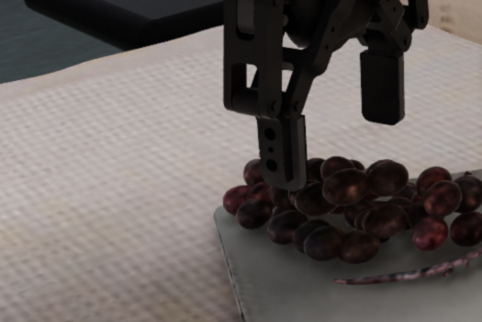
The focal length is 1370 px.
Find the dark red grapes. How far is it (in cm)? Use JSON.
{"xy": [322, 240], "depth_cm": 67.1}
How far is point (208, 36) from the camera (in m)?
1.08
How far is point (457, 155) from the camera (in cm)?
81.7
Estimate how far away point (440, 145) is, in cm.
83.4
